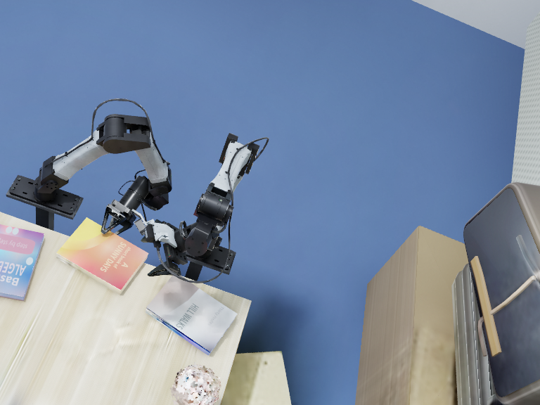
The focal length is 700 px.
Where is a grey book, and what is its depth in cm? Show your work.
Location: (174, 306)
Edges: (159, 291), (223, 335)
Apparent span = sqrt((223 - 159)^2 + (335 - 291)^2) = 78 px
Actual span ≈ 22.4 cm
Distance = focal length * actual span / apparent span = 700 * 22.4 / 78 = 201.0 cm
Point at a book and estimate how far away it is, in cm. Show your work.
Location: (105, 249)
Edges: (70, 236), (134, 274)
Apparent span = sqrt((134 - 70)^2 + (274 - 236)^2) = 74 px
Actual span ≈ 22.1 cm
Distance = focal length * actual span / apparent span = 700 * 22.1 / 74 = 209.1 cm
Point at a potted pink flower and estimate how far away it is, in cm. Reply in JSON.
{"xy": [197, 387], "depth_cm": 174.1}
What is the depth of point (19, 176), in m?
2.120
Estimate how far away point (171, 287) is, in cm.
202.8
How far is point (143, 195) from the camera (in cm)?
211.2
